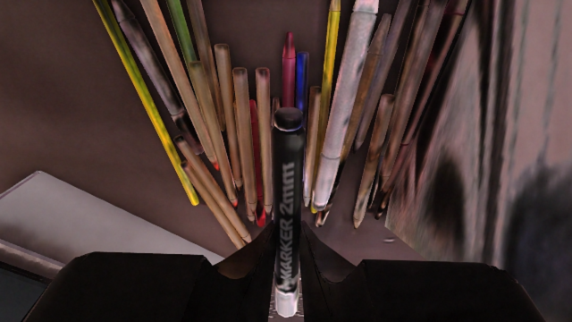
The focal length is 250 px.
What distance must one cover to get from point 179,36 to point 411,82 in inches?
5.46

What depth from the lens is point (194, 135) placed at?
0.175 metres

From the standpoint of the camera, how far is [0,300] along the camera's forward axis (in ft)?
0.549

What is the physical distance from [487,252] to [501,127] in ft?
0.171

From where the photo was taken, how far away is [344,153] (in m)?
0.177

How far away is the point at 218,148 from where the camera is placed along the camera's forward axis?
174 millimetres

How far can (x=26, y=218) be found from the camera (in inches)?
7.10

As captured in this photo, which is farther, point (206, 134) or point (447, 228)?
point (206, 134)

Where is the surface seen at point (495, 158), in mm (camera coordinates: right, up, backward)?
(88, 1, -104)

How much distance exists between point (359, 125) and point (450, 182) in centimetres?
6.3

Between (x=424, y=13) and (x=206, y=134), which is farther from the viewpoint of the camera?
(x=206, y=134)

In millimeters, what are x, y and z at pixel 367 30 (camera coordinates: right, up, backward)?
(43, 68, -130)

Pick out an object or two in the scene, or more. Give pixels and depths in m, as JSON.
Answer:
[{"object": "black marker", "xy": [282, 187], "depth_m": 0.117}, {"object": "grey ballpoint pen", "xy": [155, 64], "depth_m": 0.149}, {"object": "red tipped pencil", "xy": [179, 141], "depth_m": 0.178}, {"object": "white marker", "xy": [351, 48], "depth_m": 0.135}, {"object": "dark reddish-brown pen", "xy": [453, 11], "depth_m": 0.128}]

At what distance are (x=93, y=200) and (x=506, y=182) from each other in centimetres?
28.4

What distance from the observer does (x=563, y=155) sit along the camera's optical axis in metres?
0.077

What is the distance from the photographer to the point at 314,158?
0.184 metres

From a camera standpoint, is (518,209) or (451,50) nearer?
(518,209)

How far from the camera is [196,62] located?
0.468 feet
